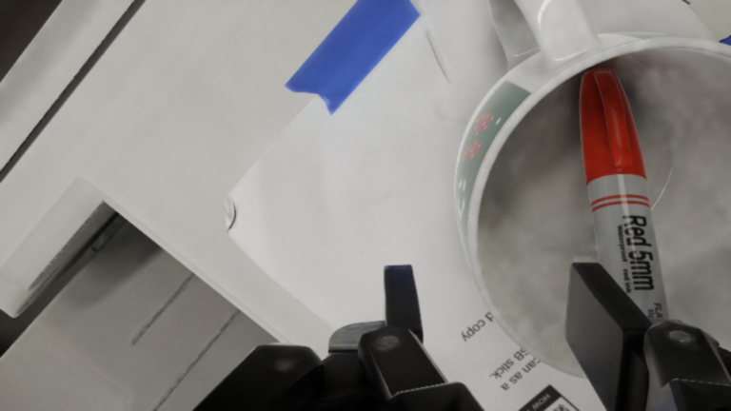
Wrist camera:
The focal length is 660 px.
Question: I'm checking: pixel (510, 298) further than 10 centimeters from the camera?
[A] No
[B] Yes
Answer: B

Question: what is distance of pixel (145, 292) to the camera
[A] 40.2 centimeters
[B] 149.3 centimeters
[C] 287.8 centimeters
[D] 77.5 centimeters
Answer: A

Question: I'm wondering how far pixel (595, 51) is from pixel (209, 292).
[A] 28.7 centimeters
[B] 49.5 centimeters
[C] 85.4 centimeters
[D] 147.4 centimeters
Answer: A

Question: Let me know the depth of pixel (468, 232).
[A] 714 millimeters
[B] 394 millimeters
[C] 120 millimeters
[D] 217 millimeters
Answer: D

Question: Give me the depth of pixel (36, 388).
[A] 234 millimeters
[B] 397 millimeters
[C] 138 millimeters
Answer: B

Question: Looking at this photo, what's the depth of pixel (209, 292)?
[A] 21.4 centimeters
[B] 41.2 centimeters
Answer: B

